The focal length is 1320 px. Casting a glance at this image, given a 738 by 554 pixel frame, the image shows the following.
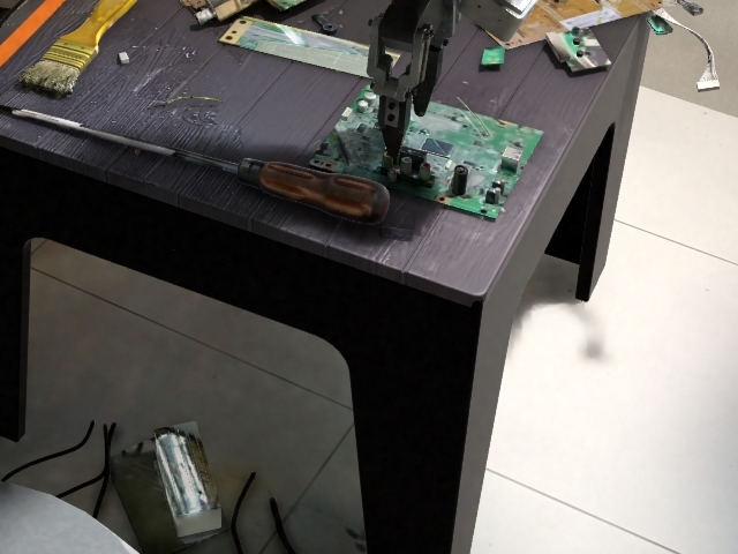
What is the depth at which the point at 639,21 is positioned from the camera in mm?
1202

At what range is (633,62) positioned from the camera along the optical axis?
4.092ft

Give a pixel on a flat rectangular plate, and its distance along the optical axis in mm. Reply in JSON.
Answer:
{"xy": [236, 34], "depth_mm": 1130}

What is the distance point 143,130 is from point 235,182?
96mm

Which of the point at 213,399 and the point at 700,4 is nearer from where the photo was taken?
the point at 213,399

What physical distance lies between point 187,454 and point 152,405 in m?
0.11

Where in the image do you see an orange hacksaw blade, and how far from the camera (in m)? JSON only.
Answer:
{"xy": [35, 24], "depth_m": 1.123}

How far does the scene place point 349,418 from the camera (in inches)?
51.99

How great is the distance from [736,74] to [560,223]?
39.4 cm

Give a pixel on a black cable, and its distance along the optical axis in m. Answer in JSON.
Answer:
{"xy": [235, 538], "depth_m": 1.197}

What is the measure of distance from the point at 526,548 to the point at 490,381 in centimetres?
25.1

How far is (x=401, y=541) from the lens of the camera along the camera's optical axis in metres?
1.12

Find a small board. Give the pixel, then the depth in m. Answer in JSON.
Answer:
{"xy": [573, 47], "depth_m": 1.135}

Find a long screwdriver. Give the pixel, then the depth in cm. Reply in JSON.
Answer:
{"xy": [339, 193], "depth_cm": 94.3}

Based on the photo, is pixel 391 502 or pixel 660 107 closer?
pixel 391 502

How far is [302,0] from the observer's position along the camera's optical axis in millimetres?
1151

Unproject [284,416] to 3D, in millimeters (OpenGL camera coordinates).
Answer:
(-85, -139, -1318)

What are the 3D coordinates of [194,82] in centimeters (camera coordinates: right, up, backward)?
(-14.3, 15.9, -107.9)

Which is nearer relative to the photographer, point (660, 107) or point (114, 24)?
point (114, 24)

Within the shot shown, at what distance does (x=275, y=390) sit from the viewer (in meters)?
1.34

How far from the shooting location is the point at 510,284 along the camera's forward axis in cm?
99.4

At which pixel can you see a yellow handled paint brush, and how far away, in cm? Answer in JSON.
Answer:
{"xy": [53, 73], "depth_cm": 105.8}

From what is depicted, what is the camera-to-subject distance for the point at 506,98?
1.09 meters
